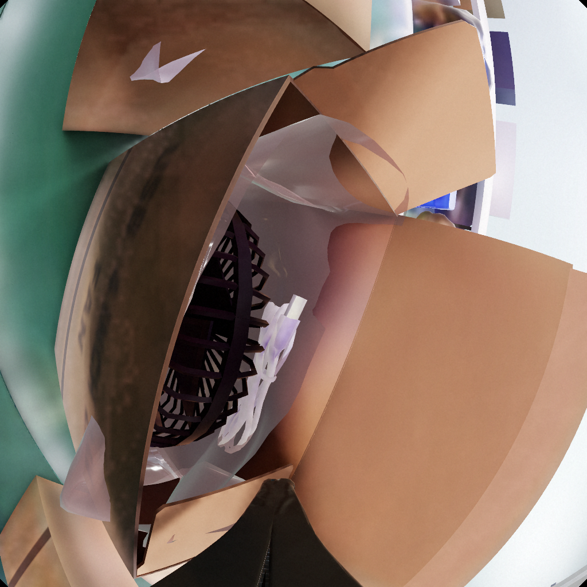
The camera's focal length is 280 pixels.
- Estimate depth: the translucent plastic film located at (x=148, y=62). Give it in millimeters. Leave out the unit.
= 80
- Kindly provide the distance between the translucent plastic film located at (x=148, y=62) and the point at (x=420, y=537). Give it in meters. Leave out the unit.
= 0.243
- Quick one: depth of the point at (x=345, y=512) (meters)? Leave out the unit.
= 0.109
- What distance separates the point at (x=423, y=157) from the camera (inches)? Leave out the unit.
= 3.5
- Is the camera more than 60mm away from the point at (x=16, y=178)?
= Yep
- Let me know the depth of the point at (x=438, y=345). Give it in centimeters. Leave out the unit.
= 10.6
